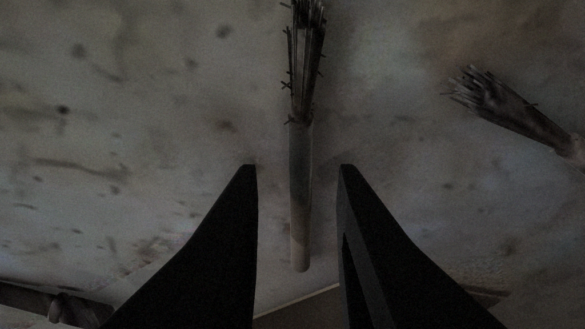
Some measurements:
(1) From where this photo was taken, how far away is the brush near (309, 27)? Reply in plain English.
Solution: I'd say 8.3cm.
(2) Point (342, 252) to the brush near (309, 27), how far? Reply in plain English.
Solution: It's about 4.5cm.
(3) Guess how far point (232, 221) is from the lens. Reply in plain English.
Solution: Estimated at 7.9cm.
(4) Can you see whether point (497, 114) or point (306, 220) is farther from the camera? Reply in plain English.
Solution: That's point (306, 220).
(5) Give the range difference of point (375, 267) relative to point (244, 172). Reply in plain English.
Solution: Something like -3.1cm.
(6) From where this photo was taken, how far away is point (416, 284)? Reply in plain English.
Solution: I'd estimate 6.3cm.
